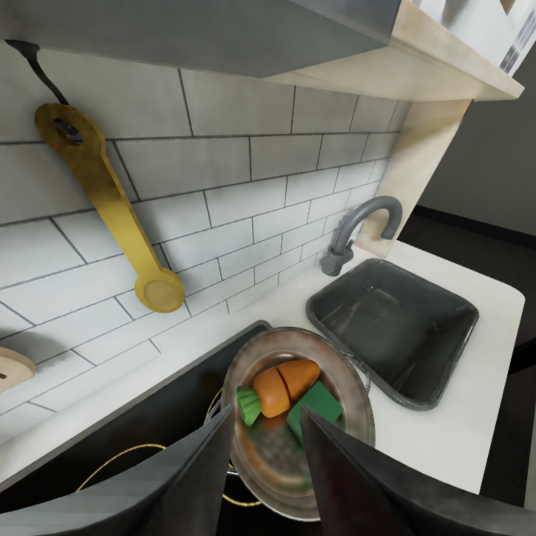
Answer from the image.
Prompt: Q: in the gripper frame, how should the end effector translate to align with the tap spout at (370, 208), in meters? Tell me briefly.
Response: 0.162 metres to the right and 0.119 metres up.

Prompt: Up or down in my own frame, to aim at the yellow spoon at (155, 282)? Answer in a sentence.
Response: Go up to aim at the yellow spoon at (155, 282).

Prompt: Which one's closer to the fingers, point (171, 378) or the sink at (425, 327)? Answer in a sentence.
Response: It's point (171, 378).

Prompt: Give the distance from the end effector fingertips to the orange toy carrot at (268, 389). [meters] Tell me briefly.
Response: About 0.071 metres.

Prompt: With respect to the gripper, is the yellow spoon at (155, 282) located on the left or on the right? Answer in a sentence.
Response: I'm going with left.

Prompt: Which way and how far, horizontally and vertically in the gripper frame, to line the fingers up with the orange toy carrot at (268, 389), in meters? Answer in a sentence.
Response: The sideways and vertical offset from the gripper's axis to the orange toy carrot at (268, 389) is 0.002 metres to the right and 0.048 metres down.

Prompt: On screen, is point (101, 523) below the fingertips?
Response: Yes.

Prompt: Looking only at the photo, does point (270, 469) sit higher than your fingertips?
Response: No.

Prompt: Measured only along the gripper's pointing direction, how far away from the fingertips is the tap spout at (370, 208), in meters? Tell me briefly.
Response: About 0.208 metres along the axis.

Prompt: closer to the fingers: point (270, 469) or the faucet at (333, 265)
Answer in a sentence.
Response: Point (270, 469) is nearer.

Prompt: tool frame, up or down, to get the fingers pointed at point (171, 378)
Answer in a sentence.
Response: To aim directly at point (171, 378), the end effector must shift, in its own frame, down.

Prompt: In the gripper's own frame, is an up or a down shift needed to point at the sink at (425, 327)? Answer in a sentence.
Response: For pointing at the sink at (425, 327), the required vertical shift in the gripper's own frame is down.

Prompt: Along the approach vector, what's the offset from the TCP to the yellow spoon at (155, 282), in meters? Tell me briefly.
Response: Looks like 0.066 metres.

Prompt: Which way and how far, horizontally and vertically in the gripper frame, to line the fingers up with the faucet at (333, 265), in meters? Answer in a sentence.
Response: The sideways and vertical offset from the gripper's axis to the faucet at (333, 265) is 0.123 metres to the right and 0.021 metres up.

